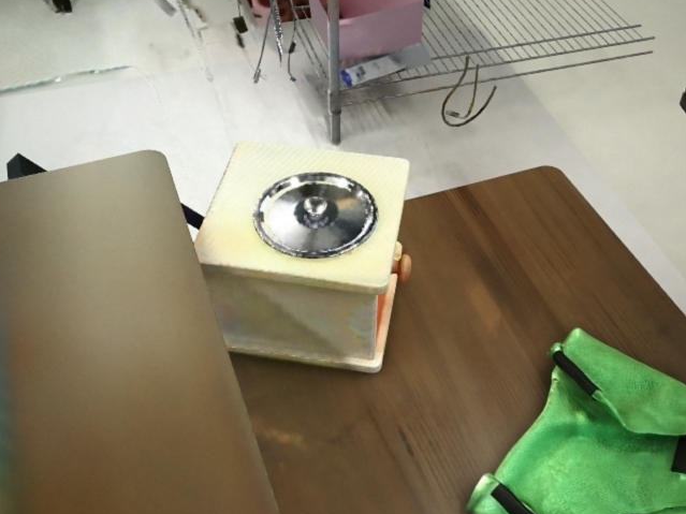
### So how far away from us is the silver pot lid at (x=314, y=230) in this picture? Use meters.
The silver pot lid at (x=314, y=230) sits about 0.608 m away.

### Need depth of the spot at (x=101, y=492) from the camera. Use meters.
Roughly 0.443 m from the viewpoint.

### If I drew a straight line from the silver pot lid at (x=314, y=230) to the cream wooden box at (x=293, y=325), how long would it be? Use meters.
Around 0.082 m, point to point.

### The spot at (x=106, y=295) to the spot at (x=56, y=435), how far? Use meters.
Around 0.110 m, point to point.

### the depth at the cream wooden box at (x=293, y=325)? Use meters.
Close to 0.635 m.

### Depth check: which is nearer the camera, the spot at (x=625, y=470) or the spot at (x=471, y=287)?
Pretty sure it's the spot at (x=625, y=470).

